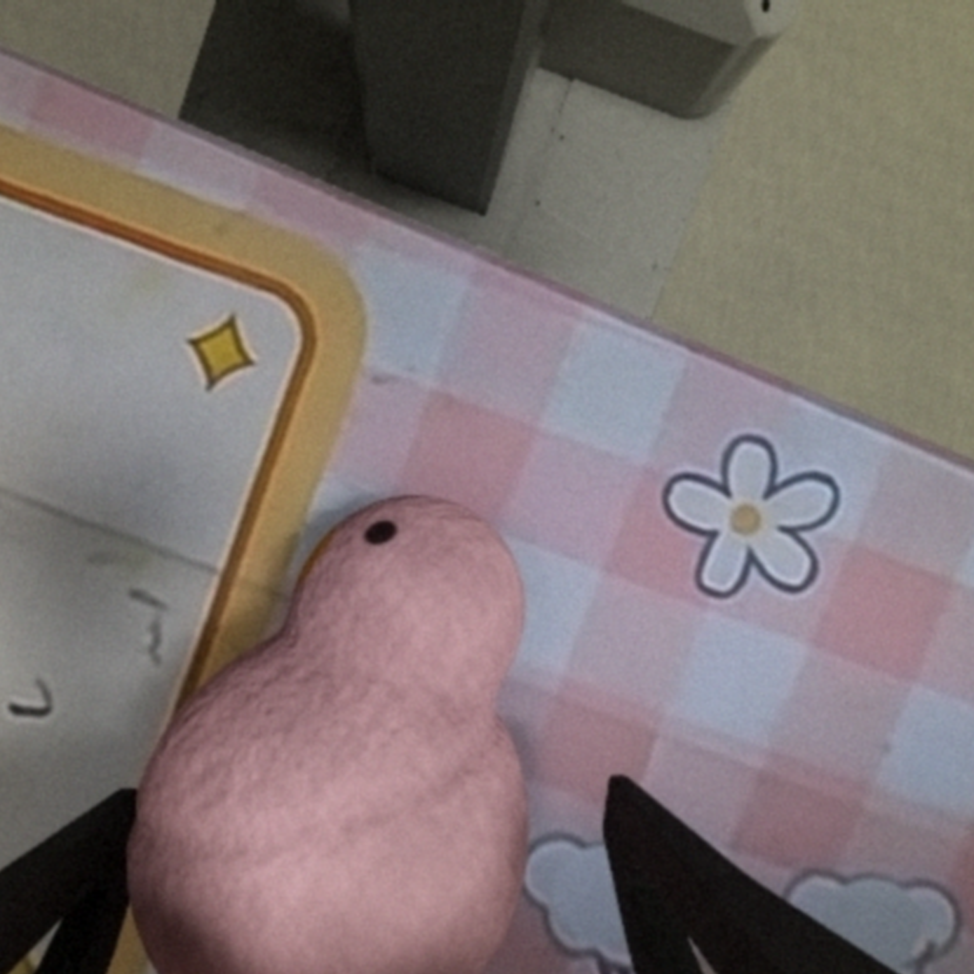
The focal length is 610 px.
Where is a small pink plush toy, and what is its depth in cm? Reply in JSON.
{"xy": [350, 895], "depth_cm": 8.1}
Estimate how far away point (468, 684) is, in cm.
10.1
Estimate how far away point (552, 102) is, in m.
0.59
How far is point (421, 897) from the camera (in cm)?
8.3
